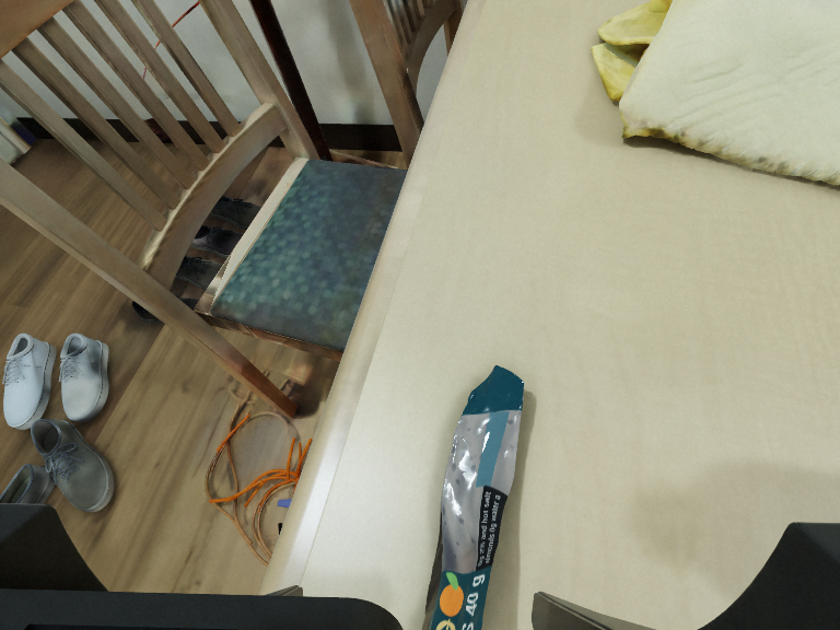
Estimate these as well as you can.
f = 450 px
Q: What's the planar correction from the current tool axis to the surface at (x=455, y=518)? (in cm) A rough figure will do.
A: right: 2, down: 3
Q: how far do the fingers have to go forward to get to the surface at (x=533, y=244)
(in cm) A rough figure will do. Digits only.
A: 21
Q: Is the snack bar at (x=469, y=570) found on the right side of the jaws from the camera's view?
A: yes
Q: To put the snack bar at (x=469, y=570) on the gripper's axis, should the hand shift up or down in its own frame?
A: down
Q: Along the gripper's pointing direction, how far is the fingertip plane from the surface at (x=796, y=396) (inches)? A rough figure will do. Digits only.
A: 4
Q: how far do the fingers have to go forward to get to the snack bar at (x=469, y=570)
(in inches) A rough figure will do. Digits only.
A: 2
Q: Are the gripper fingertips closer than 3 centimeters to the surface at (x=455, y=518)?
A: no
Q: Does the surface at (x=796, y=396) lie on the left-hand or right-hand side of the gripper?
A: right
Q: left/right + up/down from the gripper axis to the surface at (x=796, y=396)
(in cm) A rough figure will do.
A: right: 20, up: 2
